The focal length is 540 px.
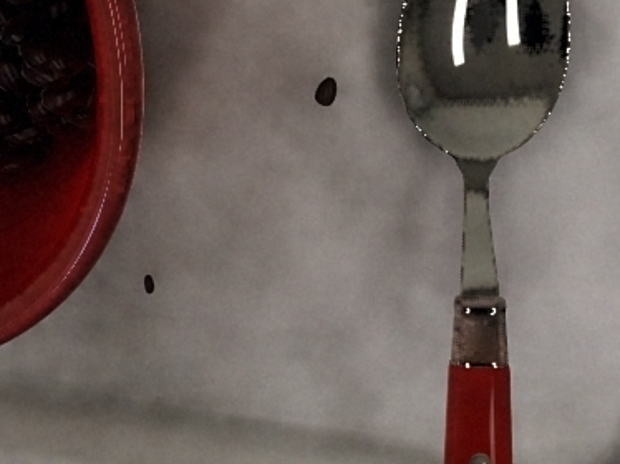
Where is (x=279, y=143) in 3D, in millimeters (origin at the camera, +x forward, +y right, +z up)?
(155, -7, 26)

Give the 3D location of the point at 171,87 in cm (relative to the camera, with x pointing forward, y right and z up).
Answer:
(15.2, -3.6, 4.0)

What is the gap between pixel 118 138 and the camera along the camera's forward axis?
0.10 m

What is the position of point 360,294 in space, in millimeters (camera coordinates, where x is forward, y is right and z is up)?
(178, 18, -19)

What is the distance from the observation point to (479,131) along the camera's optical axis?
123mm

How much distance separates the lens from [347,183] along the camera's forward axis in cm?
15.8

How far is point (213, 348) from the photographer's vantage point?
200 mm

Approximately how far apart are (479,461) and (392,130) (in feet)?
0.28

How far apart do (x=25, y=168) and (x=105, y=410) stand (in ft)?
0.32

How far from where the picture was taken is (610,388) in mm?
183

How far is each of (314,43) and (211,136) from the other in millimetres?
41

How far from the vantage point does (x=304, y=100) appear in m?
0.15

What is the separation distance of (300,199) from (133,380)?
0.316ft

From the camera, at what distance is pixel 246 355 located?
0.654 ft

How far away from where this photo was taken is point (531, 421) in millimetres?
196

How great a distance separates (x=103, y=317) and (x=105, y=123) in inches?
4.51

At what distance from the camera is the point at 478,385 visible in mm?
115
